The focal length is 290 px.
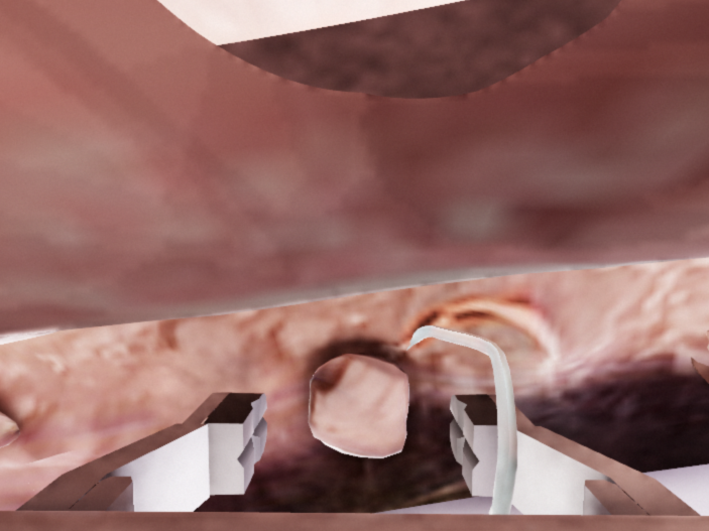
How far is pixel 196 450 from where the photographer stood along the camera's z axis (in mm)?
66

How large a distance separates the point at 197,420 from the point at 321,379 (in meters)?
0.034

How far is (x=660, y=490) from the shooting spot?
0.048 metres

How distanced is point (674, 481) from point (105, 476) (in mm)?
132

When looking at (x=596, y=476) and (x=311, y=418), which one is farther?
(x=311, y=418)

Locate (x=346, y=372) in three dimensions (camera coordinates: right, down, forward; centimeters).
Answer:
(-0.2, 3.5, 8.9)

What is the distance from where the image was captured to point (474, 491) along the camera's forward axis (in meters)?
0.069

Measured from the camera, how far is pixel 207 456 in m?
0.069

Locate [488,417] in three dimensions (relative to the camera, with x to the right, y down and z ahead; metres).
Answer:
(0.033, 0.039, 0.071)

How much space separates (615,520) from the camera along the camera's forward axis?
36 mm

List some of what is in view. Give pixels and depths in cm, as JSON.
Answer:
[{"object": "soil clod", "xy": [357, 384], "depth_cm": 8.8}]

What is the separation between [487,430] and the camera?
6.8 cm

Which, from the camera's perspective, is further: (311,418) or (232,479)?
(311,418)

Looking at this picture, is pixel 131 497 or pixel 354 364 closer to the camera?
pixel 131 497

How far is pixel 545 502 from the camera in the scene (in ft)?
0.198

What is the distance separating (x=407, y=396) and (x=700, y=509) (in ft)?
0.257

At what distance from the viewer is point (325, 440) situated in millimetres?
92

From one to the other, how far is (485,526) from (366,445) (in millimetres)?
63
